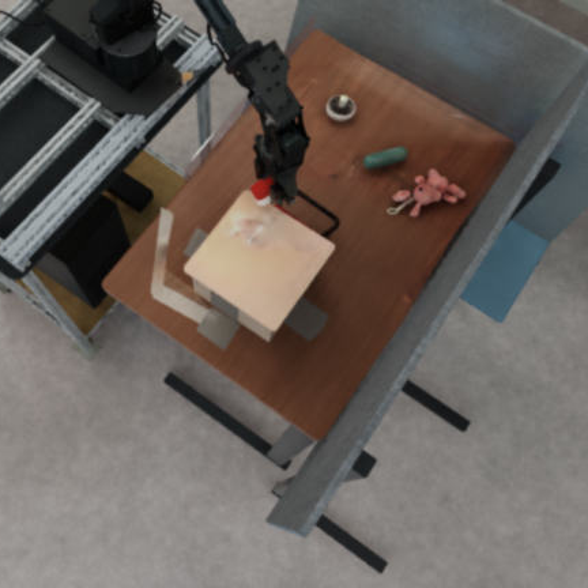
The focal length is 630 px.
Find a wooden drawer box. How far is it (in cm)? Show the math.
Position in the image: (263, 257)
Edge pixels: (189, 275), (327, 259)
Size in pixels = √((327 - 189)² + (275 - 259)²) = 139 px
Real size ≈ 19.2 cm
Depth = focal length × real size / size in pixels = 630 × 19.2 / 139 = 87.0 cm
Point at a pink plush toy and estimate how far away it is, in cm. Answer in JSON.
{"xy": [434, 193], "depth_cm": 99.1}
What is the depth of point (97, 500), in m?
1.52
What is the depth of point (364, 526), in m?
1.51
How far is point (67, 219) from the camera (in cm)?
101.1
